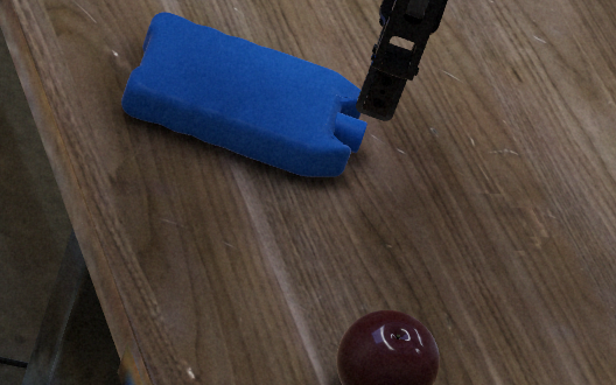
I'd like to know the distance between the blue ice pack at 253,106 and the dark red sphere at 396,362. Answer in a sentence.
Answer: That's roughly 0.24m.
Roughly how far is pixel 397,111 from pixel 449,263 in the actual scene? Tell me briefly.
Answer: About 0.14m apart.
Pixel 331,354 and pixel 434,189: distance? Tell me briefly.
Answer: roughly 0.18m
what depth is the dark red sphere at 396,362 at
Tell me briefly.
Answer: 1.76m or so.
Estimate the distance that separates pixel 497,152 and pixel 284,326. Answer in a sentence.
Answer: It comes to 0.25m.
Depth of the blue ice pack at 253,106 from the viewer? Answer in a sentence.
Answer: It's about 1.94m away.
